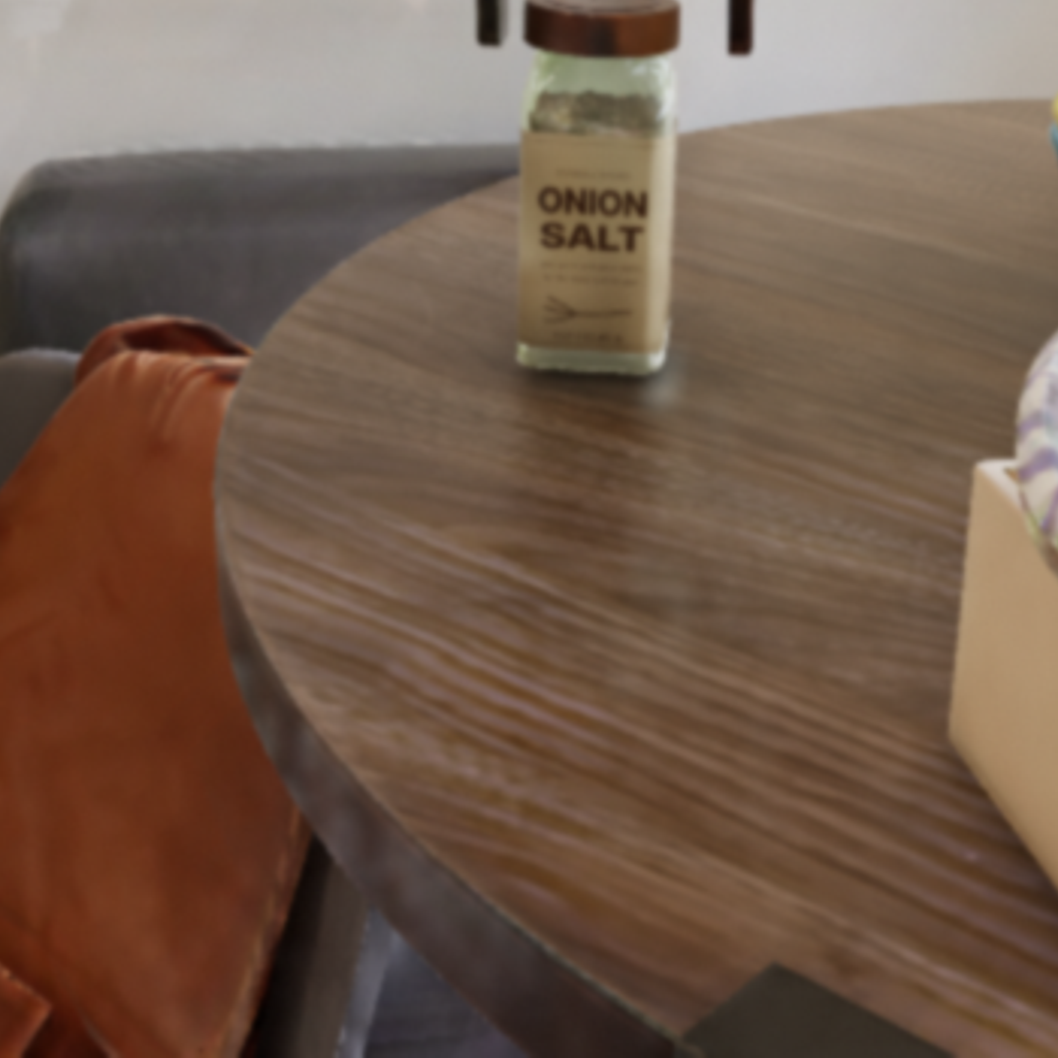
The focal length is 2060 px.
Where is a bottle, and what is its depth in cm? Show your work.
Location: (612, 116)
Edges: (594, 371), (599, 57)
Apparent size = sqrt((599 - 594)^2 + (371 - 57)^2) = 314 px
Physical size: about 9.2 cm
Distance from the camera = focal length * physical size / apparent size = 2060 * 9.2 / 314 = 60.4 cm
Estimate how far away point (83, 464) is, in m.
1.135
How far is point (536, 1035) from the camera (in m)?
0.360
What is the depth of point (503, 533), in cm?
50.3
